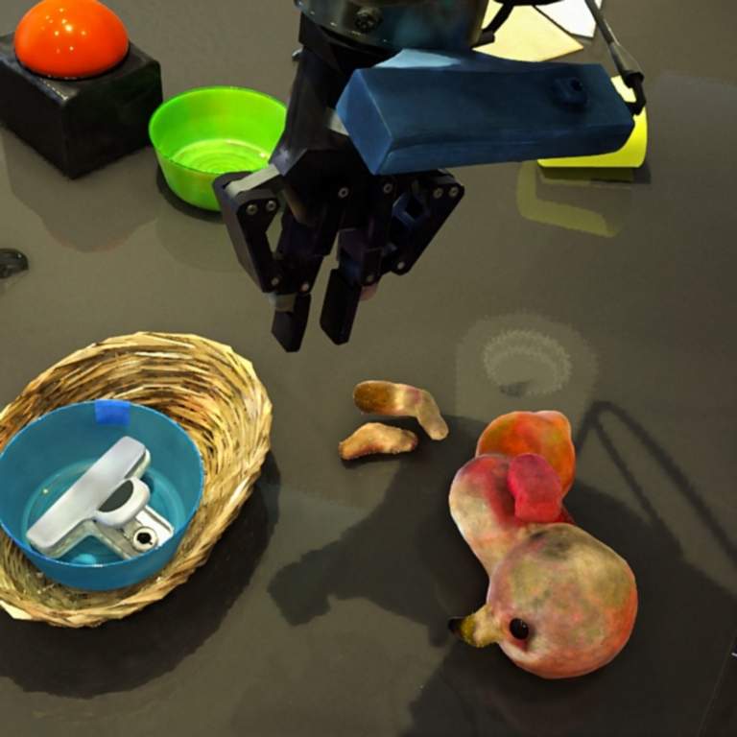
From this vantage point, how far off is the orange pink plush toy at (551,582)? Answer in cm. Format: JSON -> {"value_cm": 68.6}
farther from camera: the white clip at (122,500) than the spot at pixel (216,210)? Format: JSON -> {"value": false}
If you stretched a string from the orange pink plush toy at (551,582) straight to the white clip at (122,500), how long would it be? Answer in cm. Format: JSON -> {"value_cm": 24.4}
What's the range from the camera to the spot at pixel (730,661)? Answer in cm. Format: JSON -> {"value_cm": 179.9}
Find the depth of the spot at pixel (445,92). Answer in cm. Format: JSON -> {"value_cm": 51.1}
I'd like the distance from the camera to the spot at pixel (476,512). Answer in cm. Format: JSON -> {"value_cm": 73.4}
What depth would a depth sensor at the camera report for the spot at pixel (509,570)? Answer in cm. Format: JSON -> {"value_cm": 70.4}
